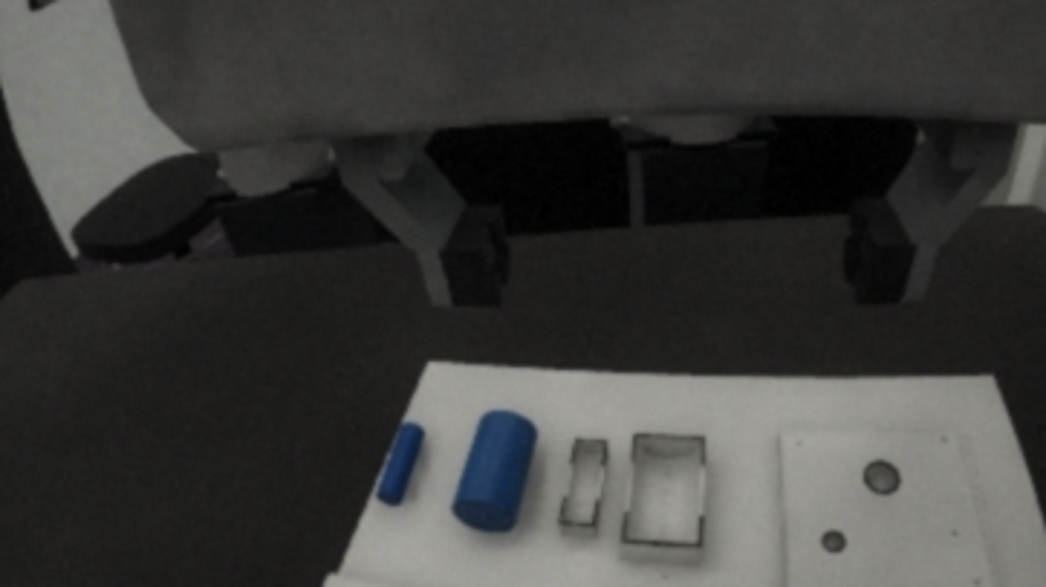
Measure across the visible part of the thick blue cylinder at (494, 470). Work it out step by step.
Real span ≈ 3.3 cm
Endpoints: (465, 463), (528, 479)
Apparent span = sqrt((528 - 465)^2 + (479 - 463)^2) = 65 px
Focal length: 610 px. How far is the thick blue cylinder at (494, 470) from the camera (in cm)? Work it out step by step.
Distance from the camera = focal length * real span / apparent span = 610 * 3.3 / 65 = 31.0 cm
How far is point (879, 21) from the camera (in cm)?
7.2
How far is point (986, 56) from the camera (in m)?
0.070
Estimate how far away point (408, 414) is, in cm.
37.1
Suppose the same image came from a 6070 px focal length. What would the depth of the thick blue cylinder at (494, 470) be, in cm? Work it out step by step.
Distance from the camera = focal length * real span / apparent span = 6070 * 3.3 / 65 = 308.2 cm
